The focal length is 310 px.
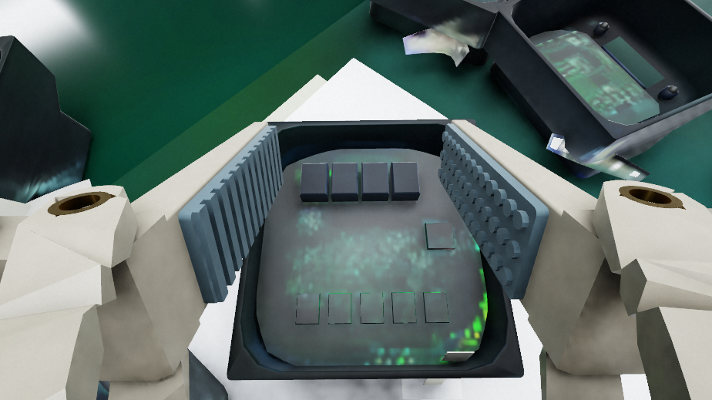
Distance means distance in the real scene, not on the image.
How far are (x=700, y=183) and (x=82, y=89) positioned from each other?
0.377 metres

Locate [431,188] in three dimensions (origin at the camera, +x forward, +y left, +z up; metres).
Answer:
(0.126, -0.030, 0.005)

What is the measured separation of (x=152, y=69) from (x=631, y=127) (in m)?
0.269

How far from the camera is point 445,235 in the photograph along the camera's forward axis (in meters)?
0.116

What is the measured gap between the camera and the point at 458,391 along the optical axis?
0.440ft

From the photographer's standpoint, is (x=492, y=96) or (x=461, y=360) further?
(x=492, y=96)

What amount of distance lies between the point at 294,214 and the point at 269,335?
1.71 inches

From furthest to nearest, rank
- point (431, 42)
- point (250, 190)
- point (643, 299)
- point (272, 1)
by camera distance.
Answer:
point (272, 1) → point (431, 42) → point (250, 190) → point (643, 299)

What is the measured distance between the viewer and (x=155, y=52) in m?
0.216

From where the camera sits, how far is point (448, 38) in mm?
185

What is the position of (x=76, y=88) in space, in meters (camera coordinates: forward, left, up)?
(0.204, 0.183, 0.074)

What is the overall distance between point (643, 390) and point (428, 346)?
0.107m

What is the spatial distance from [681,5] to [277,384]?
0.268 meters

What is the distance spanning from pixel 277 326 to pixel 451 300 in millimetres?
60

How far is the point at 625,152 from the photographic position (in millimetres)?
158

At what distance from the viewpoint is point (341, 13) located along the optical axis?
22.8 centimetres

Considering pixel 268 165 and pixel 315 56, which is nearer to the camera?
pixel 268 165

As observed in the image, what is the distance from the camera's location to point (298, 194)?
0.411ft

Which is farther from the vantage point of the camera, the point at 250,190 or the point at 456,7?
the point at 456,7

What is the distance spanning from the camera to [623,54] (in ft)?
0.685

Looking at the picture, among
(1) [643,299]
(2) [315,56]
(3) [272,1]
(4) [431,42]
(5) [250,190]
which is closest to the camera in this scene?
(1) [643,299]

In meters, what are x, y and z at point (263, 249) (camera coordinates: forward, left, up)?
(0.117, 0.034, -0.018)

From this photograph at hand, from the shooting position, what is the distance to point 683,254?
0.029 metres
